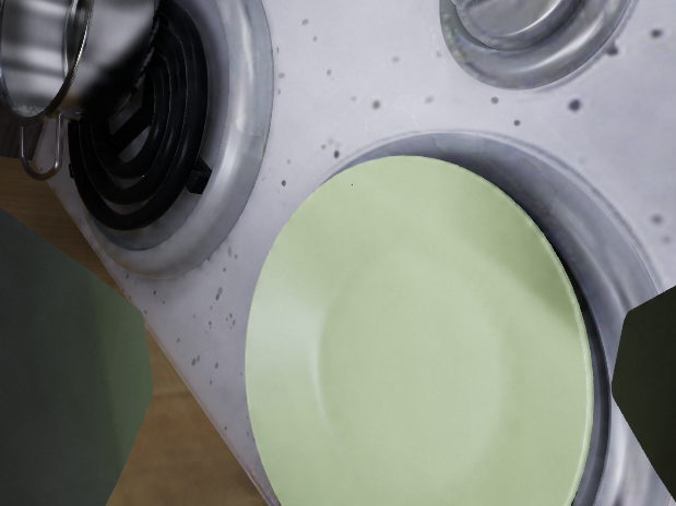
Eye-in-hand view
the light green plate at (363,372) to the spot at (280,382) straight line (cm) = 2.7
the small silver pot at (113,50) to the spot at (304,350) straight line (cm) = 12.6
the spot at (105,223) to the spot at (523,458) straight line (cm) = 19.3
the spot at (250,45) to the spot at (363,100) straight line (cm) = 5.0
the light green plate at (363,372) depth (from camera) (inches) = 7.0
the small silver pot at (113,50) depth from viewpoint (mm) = 239
